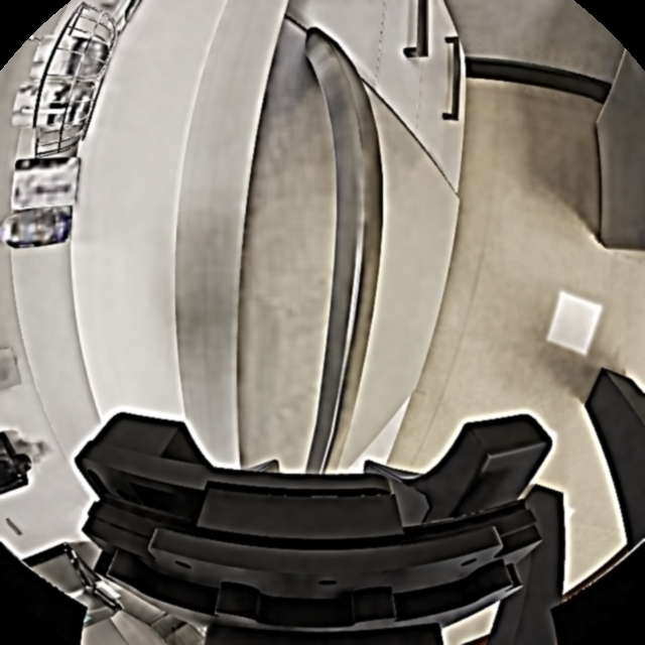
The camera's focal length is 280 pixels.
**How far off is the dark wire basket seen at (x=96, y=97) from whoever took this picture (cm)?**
Roughly 23.8 centimeters.

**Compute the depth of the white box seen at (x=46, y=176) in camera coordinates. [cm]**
Roughly 26.4 centimeters.

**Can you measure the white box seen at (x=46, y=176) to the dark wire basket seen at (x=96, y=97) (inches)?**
Roughly 6.2 inches.

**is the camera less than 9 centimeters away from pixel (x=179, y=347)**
No.

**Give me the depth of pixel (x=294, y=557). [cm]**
Roughly 2.6 centimeters.

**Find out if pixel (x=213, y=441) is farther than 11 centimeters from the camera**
Yes.

